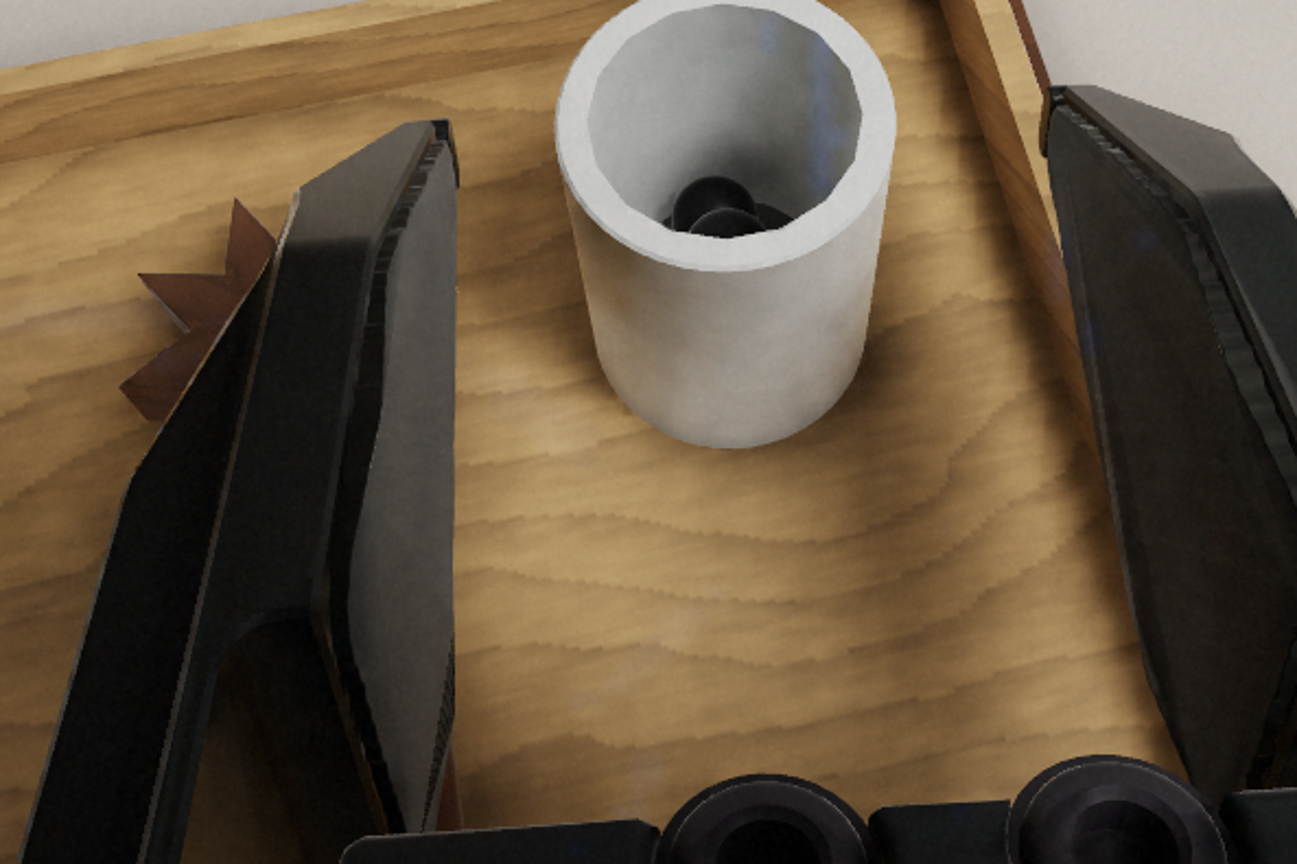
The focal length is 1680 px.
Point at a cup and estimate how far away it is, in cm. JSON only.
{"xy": [810, 141], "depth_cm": 13.4}
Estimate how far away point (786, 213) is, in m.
0.147
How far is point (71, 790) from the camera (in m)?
0.076
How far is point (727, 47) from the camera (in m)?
0.127
